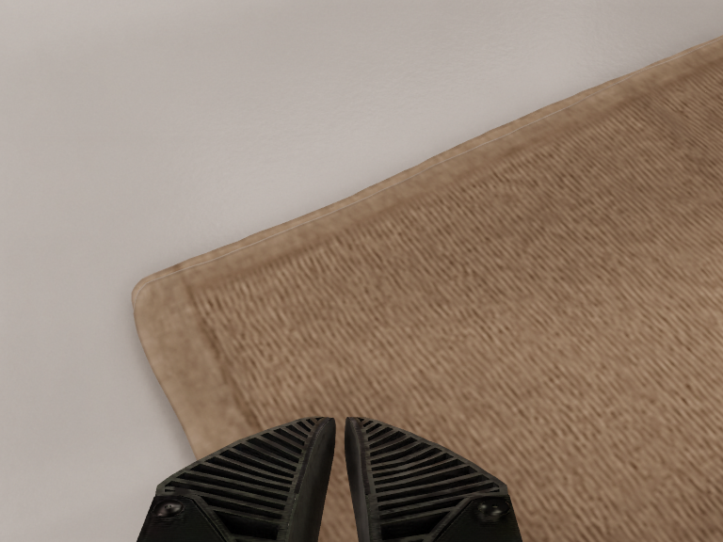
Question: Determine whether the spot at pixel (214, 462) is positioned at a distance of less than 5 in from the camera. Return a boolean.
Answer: false

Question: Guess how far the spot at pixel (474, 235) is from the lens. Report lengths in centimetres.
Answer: about 26.9 cm

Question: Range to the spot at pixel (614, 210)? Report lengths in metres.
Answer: about 0.276 m

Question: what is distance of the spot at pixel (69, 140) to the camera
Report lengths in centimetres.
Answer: about 29.9 cm

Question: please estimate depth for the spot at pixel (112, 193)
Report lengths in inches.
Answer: about 11.2 in

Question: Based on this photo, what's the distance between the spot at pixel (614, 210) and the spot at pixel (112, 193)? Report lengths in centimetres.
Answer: about 16.6 cm

